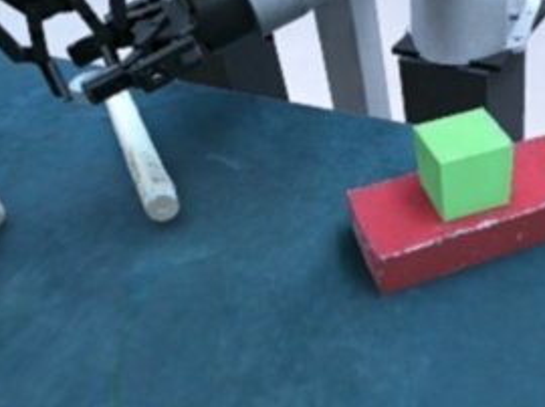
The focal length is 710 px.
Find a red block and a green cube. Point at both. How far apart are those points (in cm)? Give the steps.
Red block: at (539, 182), depth ≈ 71.2 cm
Green cube: at (457, 144), depth ≈ 65.7 cm
Offset across the image ≈ 9.5 cm
Depth offset = 71.2 − 65.7 = 5.5 cm
Straight-line distance = √(offset across the image² + depth offset²) = √(9.5² + 5.5²) = 11.0 cm
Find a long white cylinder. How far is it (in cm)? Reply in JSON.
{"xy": [154, 188], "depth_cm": 81.1}
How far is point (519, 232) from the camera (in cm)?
69.9
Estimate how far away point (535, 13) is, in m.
1.04
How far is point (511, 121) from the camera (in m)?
1.11
